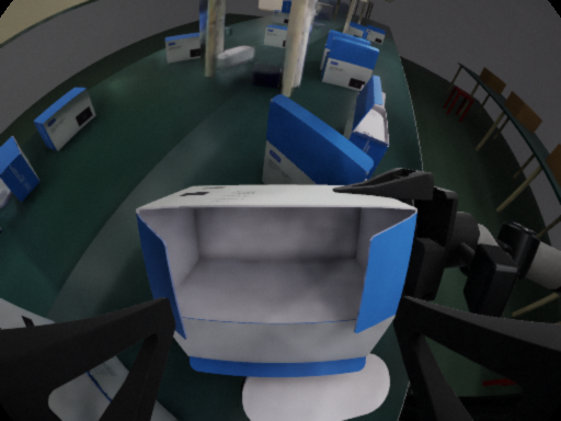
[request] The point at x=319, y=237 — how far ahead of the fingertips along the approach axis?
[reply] 16 centimetres.
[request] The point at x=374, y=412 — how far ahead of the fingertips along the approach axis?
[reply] 10 centimetres.
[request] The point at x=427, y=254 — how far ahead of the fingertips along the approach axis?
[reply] 8 centimetres.
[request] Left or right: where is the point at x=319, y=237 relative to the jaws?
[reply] Right.
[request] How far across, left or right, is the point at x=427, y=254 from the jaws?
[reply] Right: 12 centimetres.
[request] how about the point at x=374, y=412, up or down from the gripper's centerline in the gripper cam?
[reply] Down.
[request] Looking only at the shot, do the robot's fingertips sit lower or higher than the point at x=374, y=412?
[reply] Higher.
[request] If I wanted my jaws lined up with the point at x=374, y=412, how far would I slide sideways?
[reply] Right: 14 centimetres.
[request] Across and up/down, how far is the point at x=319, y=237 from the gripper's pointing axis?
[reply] Right: 4 centimetres, down: 3 centimetres.
